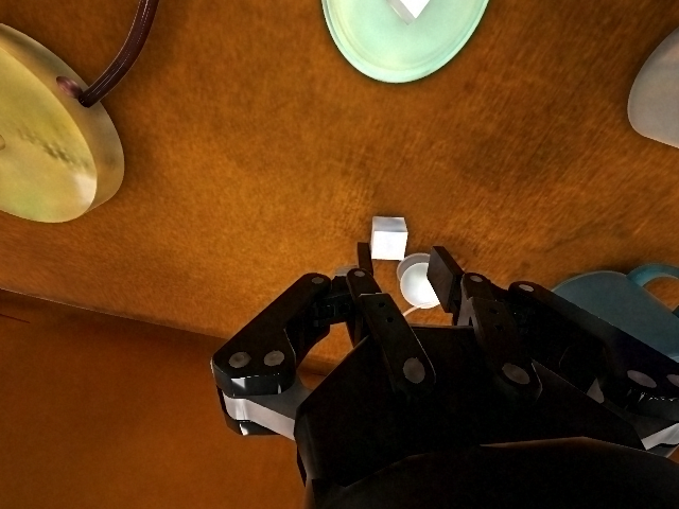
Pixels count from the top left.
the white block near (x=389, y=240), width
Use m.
0.026 m
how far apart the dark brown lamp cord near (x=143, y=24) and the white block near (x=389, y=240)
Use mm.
183 mm
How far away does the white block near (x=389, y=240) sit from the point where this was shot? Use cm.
20.1 cm
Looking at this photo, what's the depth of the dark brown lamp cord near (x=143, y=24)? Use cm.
14.0 cm
